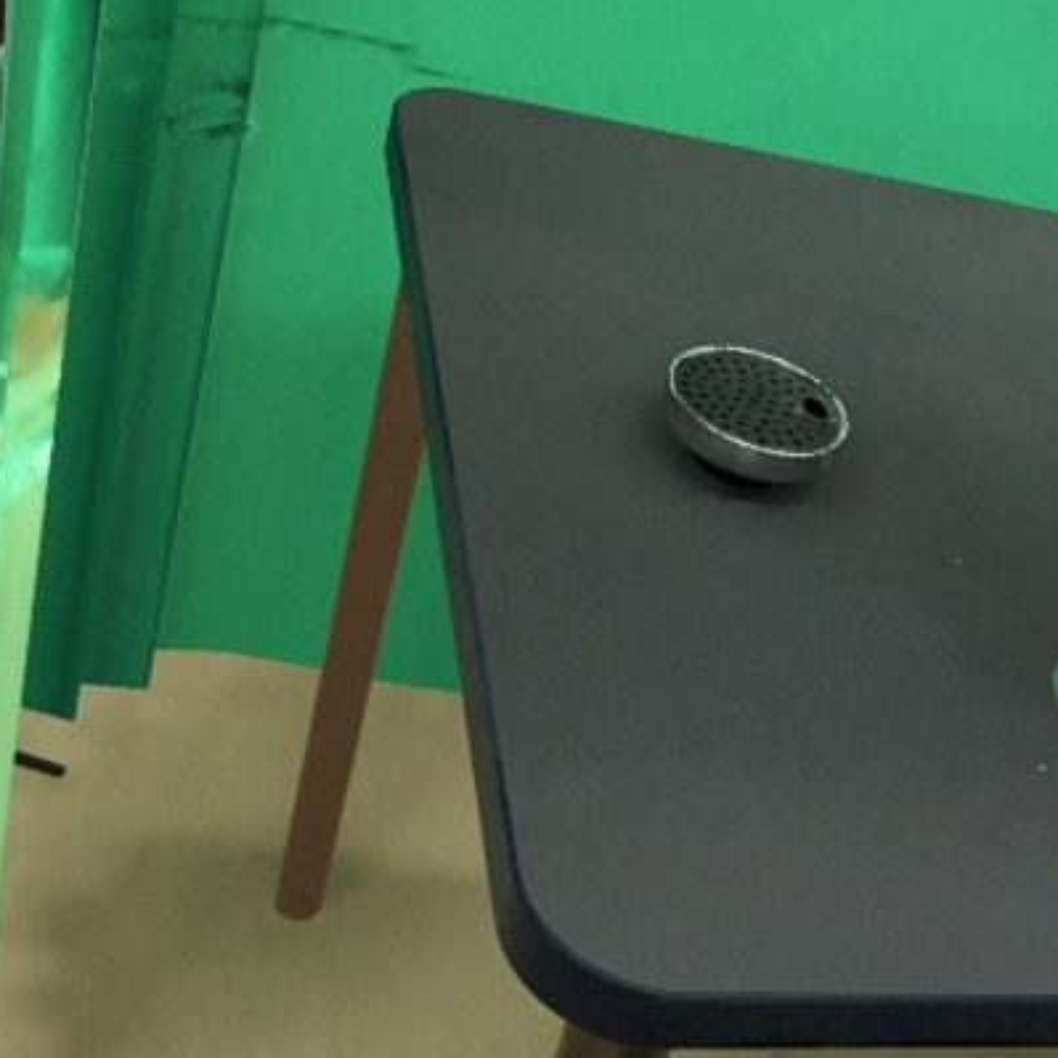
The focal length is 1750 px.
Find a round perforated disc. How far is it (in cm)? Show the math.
Location: (754, 414)
Edges: (674, 374), (838, 429)
Size in pixels = √((838 - 674)² + (429 - 374)²) = 173 px
Real size ≈ 8.2 cm
Distance = focal length · real size / size in pixels = 1750 · 8.2 / 173 = 82.9 cm
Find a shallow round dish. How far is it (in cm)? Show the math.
Location: (735, 454)
Edges: (665, 392), (837, 449)
Size in pixels = √((837 - 665)² + (449 - 392)²) = 181 px
Real size ≈ 8.4 cm
Distance = focal length · real size / size in pixels = 1750 · 8.4 / 181 = 81.2 cm
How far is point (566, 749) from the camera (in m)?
0.65
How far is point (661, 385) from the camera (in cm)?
88.3
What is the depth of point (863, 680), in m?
0.74
